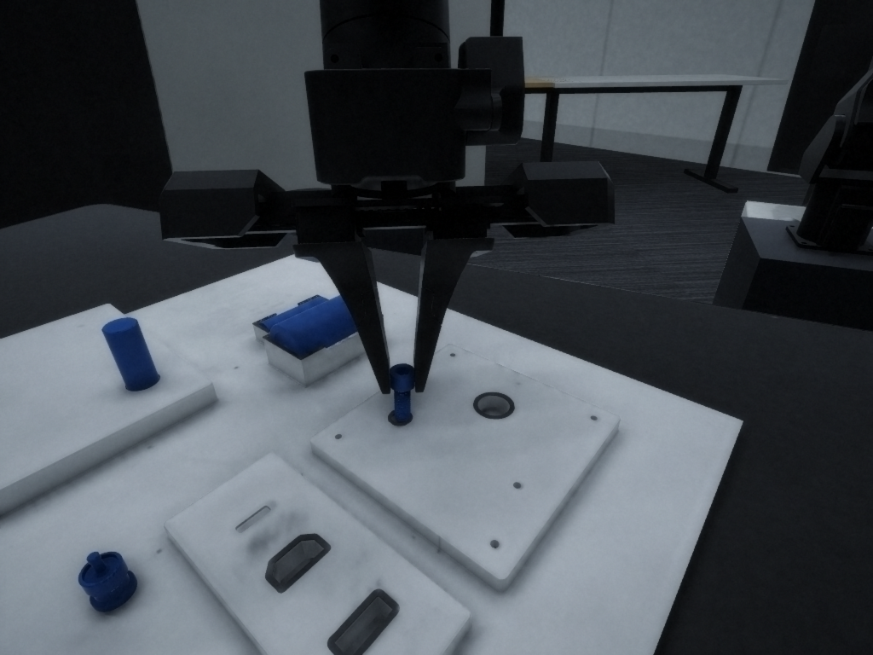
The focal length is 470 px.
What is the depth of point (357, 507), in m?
0.202
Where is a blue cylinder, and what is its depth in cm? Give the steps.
Pixel: (129, 341)
Edge pixels: (116, 318), (146, 388)
Size in pixels = √((146 − 116)² + (388 − 318)²) = 76 px
True size ≈ 4.0 cm
Depth = focal length × true size ÷ size in pixels = 470 × 4.0 ÷ 76 = 24.7 cm
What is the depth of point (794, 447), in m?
0.238
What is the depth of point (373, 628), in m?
0.162
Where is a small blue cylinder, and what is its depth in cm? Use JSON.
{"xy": [402, 380], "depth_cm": 21.9}
